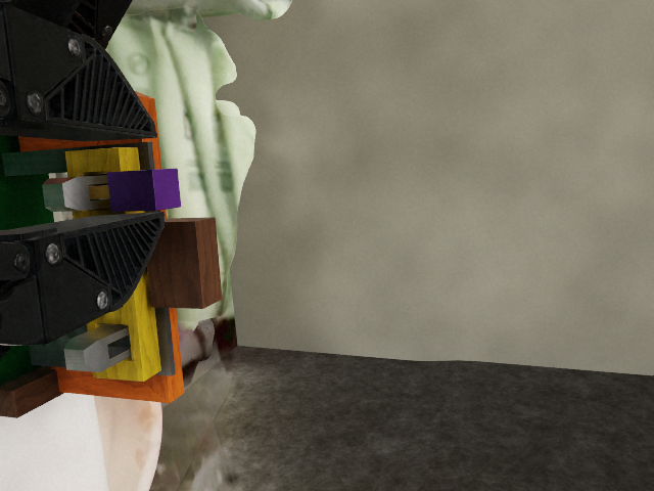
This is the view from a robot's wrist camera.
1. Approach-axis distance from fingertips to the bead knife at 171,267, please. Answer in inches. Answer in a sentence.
The approach-axis offset between the TCP and the bead knife at 171,267 is 0.8 in.
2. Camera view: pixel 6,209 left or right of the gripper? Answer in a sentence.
Measured against the claw, pixel 6,209 lies left.
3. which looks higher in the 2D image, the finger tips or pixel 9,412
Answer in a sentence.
In the 2D image, the finger tips appear higher than pixel 9,412.
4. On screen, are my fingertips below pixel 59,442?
No.
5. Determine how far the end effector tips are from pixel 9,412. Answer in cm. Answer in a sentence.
From the fingertips, the distance to pixel 9,412 comes to 11.9 cm.
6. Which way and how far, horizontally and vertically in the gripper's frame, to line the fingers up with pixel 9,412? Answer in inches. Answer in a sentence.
To center pixel 9,412 on the tool axis, the gripper moves 2.7 in left and 3.7 in down.
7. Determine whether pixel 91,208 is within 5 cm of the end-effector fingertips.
Yes.
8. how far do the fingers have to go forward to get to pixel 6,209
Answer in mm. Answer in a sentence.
In the pointing direction, the distance still to close between the jaws and pixel 6,209 is 44 mm.
